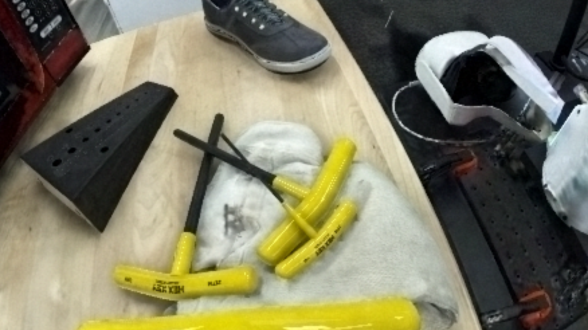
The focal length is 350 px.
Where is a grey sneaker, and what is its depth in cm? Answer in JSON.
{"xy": [271, 47], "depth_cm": 41.6}
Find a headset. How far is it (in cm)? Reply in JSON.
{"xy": [496, 71], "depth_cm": 45.6}
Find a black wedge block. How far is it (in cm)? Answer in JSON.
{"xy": [97, 146], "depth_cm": 34.9}
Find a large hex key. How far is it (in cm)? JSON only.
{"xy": [322, 200], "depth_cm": 26.8}
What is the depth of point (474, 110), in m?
0.403
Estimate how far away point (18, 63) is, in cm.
39.2
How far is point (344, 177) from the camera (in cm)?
28.6
